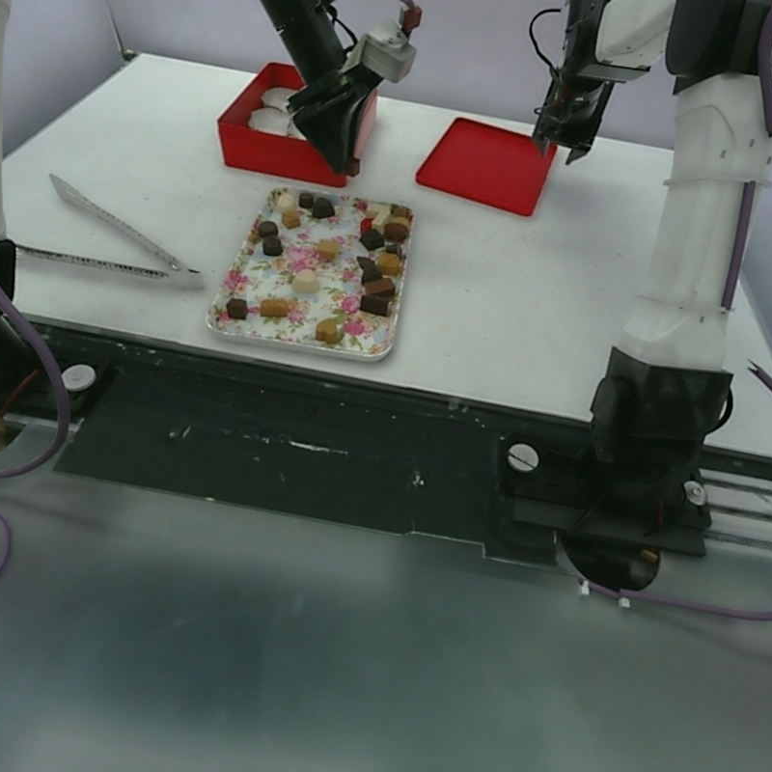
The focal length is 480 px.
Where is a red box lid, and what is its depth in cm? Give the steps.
Location: (508, 162)
Edge pixels: (433, 147), (545, 182)
Size in the image = sqrt((545 - 433)^2 + (182 - 147)^2) = 117 px
Physical size ≈ 20.5 cm
Depth = focal length * physical size / size in the image = 480 * 20.5 / 117 = 84.1 cm
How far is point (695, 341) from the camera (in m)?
0.36
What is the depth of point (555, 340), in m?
0.60
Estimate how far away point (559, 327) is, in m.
0.62
